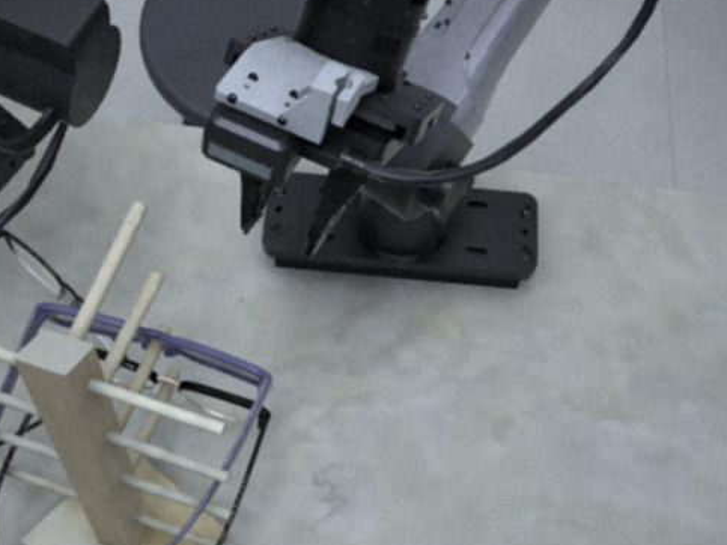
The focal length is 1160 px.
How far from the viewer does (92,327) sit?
689 millimetres

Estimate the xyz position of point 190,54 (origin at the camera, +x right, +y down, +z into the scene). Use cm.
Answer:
(-19.6, -24.7, 131.3)

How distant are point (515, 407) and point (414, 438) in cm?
7.6

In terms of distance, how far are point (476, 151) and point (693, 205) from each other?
94.0 cm

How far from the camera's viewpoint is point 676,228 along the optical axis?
2.940ft

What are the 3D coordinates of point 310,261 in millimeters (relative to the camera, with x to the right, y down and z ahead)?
(-39, -8, 849)

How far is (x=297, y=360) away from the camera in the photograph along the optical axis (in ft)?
2.704

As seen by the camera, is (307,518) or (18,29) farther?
(307,518)

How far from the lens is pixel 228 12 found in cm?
134.7

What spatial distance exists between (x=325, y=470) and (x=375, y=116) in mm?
313

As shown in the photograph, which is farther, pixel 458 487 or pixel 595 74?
pixel 458 487

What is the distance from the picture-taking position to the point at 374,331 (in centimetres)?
83.8

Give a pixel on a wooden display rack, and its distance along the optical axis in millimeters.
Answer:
(104,527), 692 millimeters

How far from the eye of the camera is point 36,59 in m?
0.570

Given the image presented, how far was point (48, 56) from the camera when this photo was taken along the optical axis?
565 millimetres

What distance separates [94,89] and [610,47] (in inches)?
58.53

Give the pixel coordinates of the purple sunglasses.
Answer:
(212, 357)

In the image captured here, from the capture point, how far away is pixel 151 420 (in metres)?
0.712

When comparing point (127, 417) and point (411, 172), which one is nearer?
point (411, 172)
